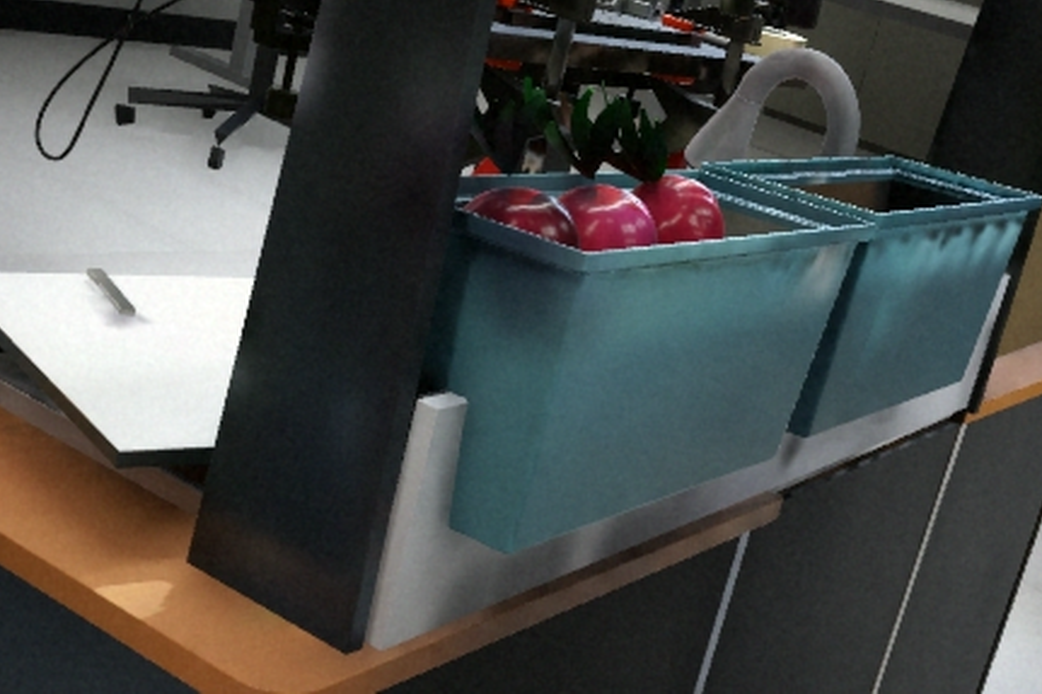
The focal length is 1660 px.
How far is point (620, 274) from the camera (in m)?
0.595
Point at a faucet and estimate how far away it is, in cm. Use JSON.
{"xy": [724, 136], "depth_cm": 107.3}
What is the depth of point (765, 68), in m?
1.051
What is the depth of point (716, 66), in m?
1.571
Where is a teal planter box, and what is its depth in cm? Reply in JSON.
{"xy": [898, 354], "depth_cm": 89.6}
